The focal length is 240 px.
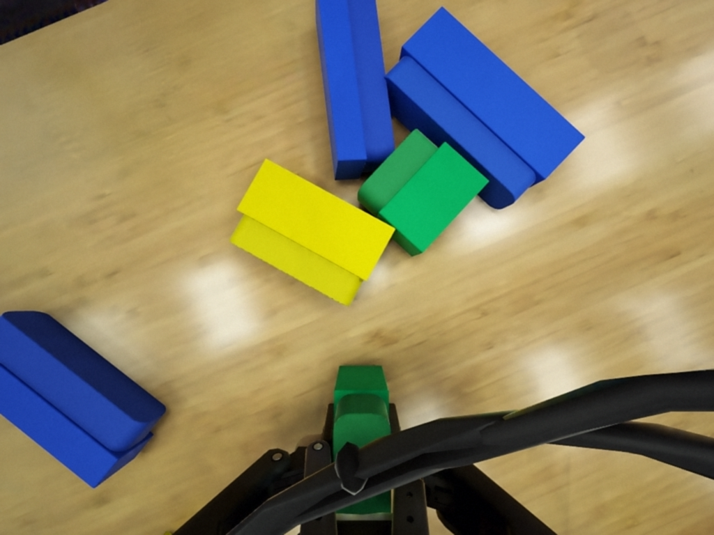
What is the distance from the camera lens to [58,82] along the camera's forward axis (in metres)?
0.192

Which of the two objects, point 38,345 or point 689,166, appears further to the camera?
point 689,166

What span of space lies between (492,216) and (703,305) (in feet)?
0.559

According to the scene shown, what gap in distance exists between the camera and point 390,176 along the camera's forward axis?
15.7 centimetres

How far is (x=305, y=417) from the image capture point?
181 mm

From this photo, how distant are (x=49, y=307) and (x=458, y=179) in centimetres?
31.2

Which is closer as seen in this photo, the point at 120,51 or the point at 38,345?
the point at 38,345

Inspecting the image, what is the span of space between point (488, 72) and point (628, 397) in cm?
19.7

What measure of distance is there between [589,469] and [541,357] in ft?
0.286

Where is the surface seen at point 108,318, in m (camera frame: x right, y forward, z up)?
(-0.189, 0.185, -0.039)

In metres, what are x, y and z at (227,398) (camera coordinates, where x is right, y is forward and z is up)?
(-0.097, 0.182, -0.098)

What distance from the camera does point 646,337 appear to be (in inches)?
7.16

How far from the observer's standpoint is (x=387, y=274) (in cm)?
18.5

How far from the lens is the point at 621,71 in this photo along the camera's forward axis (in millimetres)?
190

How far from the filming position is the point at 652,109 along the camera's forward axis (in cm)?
18.8

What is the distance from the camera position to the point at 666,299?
0.183 m
